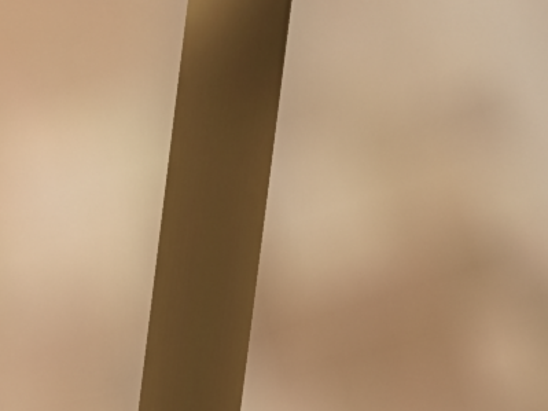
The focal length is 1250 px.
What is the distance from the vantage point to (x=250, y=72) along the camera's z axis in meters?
0.11

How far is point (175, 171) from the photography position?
4.34 inches

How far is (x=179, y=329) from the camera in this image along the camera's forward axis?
11.0 centimetres

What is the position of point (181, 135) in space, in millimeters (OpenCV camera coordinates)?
(-8, -6, 110)

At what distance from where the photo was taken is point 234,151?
11.0 cm

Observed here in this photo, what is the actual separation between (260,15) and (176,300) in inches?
1.02

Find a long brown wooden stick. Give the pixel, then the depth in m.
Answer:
[224,164], 0.110 m

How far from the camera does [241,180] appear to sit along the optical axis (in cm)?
11.0

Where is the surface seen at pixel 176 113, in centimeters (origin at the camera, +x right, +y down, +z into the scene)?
(-0.9, -0.8, 11.0)

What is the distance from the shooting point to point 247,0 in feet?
0.36

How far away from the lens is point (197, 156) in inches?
4.34

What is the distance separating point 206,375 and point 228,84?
2.6cm

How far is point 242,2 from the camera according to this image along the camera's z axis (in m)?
0.11

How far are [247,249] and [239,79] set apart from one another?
1.5 cm
